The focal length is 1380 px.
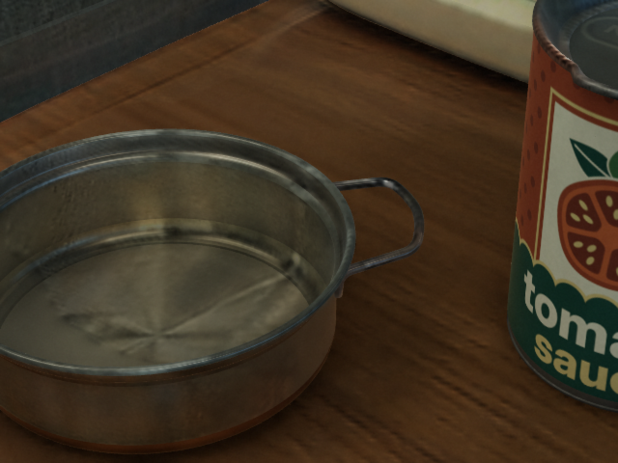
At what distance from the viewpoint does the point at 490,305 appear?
350 mm

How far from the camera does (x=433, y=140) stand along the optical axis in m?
0.418

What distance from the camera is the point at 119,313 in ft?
1.142

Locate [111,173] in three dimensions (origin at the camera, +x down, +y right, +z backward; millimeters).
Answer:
(-15, -52, -363)

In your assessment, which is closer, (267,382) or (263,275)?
(267,382)

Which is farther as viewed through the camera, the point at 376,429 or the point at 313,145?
the point at 313,145

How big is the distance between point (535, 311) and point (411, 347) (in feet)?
0.112

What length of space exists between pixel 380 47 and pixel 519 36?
0.054 metres

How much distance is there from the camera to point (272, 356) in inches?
11.87

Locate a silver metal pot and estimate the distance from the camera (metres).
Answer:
[121, 332], 0.342 metres

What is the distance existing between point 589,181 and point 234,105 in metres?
0.174

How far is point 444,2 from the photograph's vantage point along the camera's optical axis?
450 mm

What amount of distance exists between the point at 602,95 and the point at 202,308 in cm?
12.2

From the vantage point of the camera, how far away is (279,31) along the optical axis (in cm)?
48.1

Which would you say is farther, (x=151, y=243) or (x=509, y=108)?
(x=509, y=108)

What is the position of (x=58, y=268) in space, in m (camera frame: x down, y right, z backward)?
(0.010, -0.066, -0.364)

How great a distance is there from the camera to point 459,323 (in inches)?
13.55

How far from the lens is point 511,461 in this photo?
304 mm
